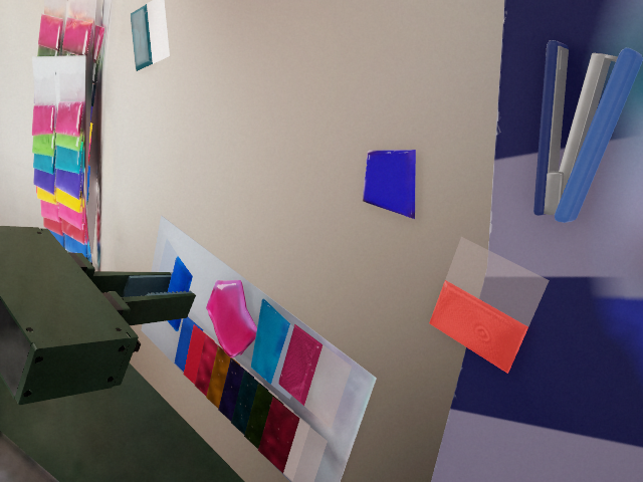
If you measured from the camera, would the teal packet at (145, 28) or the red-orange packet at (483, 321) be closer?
the red-orange packet
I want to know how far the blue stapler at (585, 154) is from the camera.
approx. 306 mm
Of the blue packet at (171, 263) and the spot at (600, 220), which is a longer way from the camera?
the blue packet at (171, 263)
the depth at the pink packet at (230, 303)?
approx. 537 mm
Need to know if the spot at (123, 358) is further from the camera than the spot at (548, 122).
yes
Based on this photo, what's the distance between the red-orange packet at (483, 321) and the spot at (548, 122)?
approx. 129 mm
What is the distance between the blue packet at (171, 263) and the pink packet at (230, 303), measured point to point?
approx. 65 mm
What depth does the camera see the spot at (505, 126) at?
approx. 355 mm
